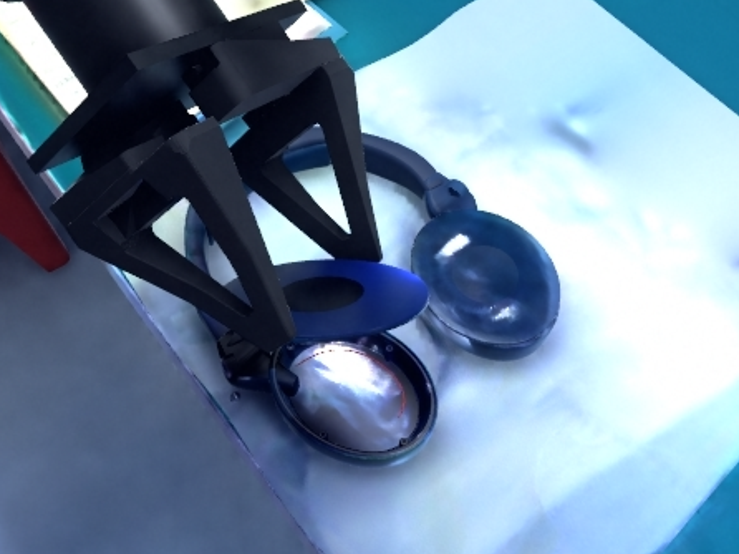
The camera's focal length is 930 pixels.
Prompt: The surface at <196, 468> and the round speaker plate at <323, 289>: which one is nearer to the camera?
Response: round speaker plate at <323, 289>

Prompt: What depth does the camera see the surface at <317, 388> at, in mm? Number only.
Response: 453

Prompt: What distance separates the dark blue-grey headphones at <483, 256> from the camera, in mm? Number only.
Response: 475

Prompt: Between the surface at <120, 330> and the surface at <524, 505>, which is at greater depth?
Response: surface at <120, 330>

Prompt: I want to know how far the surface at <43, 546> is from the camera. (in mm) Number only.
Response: 1089

